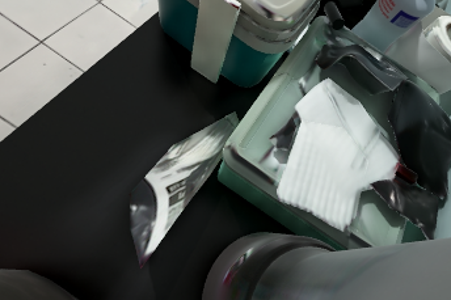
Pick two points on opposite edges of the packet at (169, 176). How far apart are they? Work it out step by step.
True size ≈ 7.2 cm
Endpoints: (154, 165), (195, 195)
Size in pixels = √((195 - 154)² + (195 - 165)²) = 51 px
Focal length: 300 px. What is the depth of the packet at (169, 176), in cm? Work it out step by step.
Distance from the camera = focal length · true size / size in pixels = 300 · 7.2 / 51 = 42.4 cm
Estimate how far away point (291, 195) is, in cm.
33.9
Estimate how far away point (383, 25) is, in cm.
51.5
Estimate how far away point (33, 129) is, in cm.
43.7
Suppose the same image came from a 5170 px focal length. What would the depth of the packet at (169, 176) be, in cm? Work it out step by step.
Distance from the camera = focal length · true size / size in pixels = 5170 · 7.2 / 51 = 729.9 cm
